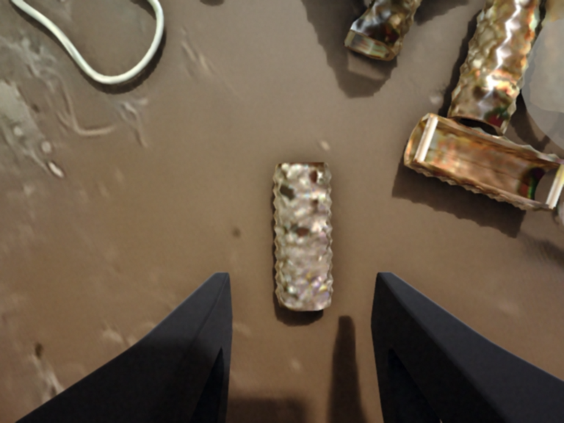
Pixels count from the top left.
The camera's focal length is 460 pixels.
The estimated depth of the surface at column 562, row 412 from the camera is 4.3 cm.
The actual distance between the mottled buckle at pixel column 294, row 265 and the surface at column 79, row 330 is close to 6.1 cm.
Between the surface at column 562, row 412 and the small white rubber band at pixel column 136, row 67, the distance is 10.9 cm.
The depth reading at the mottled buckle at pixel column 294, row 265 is 10.7 cm.
